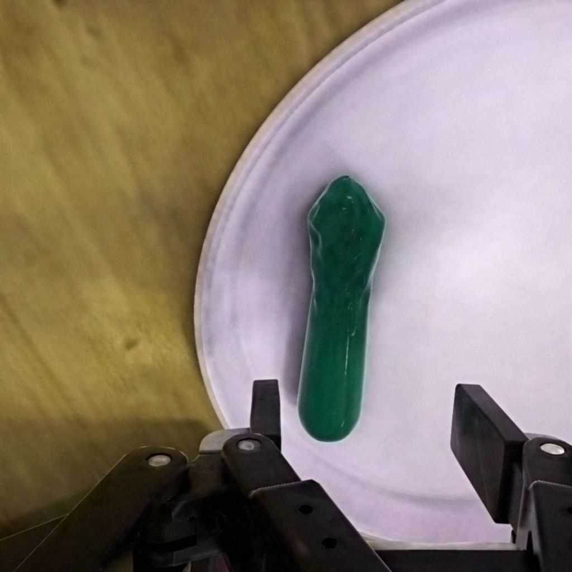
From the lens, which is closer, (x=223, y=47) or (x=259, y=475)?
(x=259, y=475)

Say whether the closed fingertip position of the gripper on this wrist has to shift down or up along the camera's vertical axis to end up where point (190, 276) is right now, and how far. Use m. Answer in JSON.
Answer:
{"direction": "up", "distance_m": 0.040}

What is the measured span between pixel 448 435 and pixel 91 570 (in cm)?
20.0

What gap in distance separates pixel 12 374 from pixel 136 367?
53 millimetres

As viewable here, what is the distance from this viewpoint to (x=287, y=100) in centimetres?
16.0

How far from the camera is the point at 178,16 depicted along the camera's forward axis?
0.559 feet

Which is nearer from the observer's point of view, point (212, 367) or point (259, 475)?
point (259, 475)

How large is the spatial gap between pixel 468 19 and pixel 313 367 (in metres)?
0.125

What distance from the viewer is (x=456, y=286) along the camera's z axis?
215 millimetres

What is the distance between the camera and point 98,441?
0.257 metres

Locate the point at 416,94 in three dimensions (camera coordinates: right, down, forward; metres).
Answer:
(0.042, -0.061, 0.180)

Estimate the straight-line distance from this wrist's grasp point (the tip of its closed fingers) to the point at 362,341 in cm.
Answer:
3.6

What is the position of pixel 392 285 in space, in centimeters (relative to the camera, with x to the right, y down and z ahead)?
(4.1, 0.0, 21.4)

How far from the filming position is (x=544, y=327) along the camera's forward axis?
224 mm

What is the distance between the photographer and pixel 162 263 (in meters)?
0.212

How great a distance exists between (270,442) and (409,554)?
0.128ft

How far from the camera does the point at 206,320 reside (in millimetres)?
197

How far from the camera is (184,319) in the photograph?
8.85 inches

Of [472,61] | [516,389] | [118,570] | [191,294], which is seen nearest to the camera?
[118,570]

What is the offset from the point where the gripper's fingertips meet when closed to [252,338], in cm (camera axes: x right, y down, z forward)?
(-3.7, -1.5, 5.6)

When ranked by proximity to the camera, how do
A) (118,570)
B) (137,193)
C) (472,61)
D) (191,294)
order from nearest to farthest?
(118,570) → (472,61) → (137,193) → (191,294)

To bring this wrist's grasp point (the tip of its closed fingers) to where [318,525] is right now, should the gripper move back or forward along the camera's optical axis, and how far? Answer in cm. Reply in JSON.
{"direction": "back", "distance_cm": 8.2}

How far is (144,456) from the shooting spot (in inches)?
4.51

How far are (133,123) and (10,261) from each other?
0.074 m

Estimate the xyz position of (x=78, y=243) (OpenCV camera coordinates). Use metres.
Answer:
(-0.077, -0.016, 0.208)

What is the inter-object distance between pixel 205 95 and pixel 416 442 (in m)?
0.175

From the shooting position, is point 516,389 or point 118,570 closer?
point 118,570
